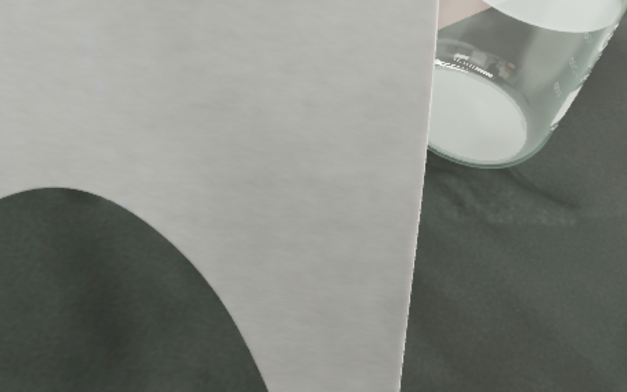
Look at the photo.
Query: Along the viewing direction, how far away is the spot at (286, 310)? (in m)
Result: 0.093 m
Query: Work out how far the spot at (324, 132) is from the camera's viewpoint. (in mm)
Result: 73 mm
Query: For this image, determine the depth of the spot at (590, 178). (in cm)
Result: 40.2 cm
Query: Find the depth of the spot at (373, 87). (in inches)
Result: 2.7 in
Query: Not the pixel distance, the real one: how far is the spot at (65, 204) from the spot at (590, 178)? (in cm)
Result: 24.6 cm
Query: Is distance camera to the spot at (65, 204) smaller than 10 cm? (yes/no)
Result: no
